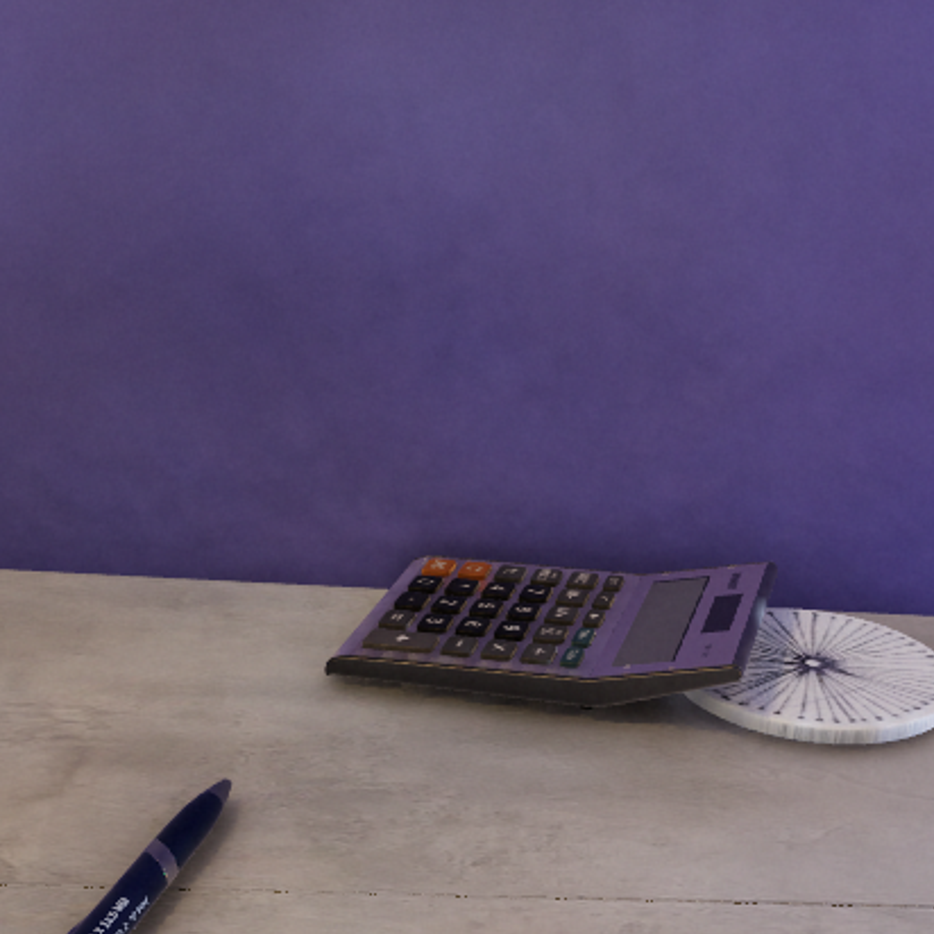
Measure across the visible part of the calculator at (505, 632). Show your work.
True span: about 14.1 cm
Edges: (356, 629), (754, 637)
Apparent span = sqrt((754 - 356)^2 + (637 - 629)^2) = 398 px
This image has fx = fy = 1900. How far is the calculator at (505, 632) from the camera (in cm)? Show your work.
Depth = focal length * true span / apparent span = 1900 * 14.1 / 398 = 67.3 cm
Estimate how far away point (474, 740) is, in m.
0.62
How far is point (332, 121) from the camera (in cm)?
67.5
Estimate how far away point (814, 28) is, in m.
0.69
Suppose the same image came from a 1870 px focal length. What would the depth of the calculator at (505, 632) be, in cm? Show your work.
Depth = focal length * true span / apparent span = 1870 * 14.1 / 398 = 66.2 cm
